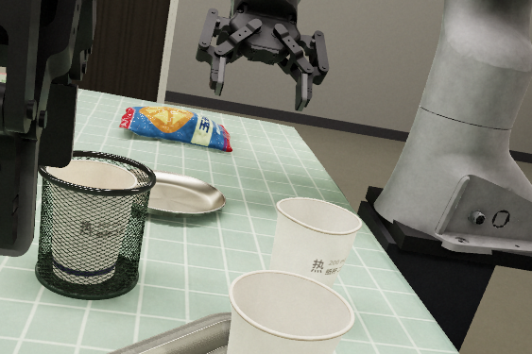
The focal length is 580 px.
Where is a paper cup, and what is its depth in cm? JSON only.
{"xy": [294, 308], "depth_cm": 37.5}
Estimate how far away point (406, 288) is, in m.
0.588
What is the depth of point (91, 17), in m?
0.222
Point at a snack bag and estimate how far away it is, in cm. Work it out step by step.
Location: (192, 130)
Edges: (123, 115), (229, 135)
Size in pixels = sqrt((229 - 123)^2 + (135 - 115)^2) = 108 px
Actual size: about 17.3 cm
Distance = focal length * actual size / size in pixels = 580 * 17.3 / 108 = 92.9 cm
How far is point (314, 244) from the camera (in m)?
0.462
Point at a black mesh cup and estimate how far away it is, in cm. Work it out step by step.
Location: (116, 286)
Edges: (74, 299), (101, 152)
Size in pixels = sqrt((101 - 74)^2 + (299 - 152)^2) = 149 px
Actual size: about 12.8 cm
Distance = focal length * actual size / size in pixels = 580 * 12.8 / 149 = 49.8 cm
